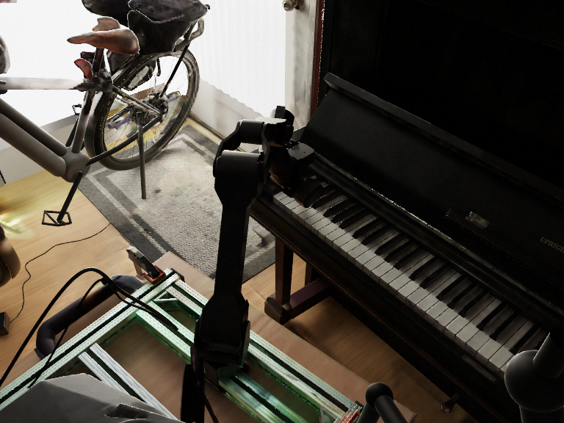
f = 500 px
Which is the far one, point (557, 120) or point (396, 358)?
point (396, 358)
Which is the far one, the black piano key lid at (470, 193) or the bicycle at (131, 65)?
the bicycle
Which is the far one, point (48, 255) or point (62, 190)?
point (62, 190)
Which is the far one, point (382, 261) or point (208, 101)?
point (208, 101)
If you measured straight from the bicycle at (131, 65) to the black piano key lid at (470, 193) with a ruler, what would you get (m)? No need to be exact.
1.5 metres
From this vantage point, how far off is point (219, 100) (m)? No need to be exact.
2.6 metres
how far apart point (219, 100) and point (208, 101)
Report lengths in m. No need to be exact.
0.1 metres
